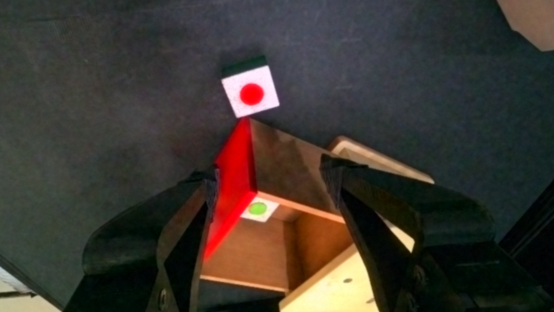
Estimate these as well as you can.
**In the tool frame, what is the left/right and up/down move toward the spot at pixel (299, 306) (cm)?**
right by 3.3 cm, down by 17.1 cm

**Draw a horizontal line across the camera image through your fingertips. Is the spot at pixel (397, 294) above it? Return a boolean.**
false

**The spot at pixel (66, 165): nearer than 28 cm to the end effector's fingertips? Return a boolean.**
true

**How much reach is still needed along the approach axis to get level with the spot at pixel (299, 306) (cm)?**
1.5 cm

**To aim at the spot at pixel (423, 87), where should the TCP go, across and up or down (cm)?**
right by 15.2 cm, up by 0.8 cm

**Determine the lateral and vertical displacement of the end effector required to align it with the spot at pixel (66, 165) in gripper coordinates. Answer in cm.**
left by 19.1 cm, down by 6.4 cm

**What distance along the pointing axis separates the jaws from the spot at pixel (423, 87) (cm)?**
10.5 cm

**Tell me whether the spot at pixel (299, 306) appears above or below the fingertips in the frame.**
below

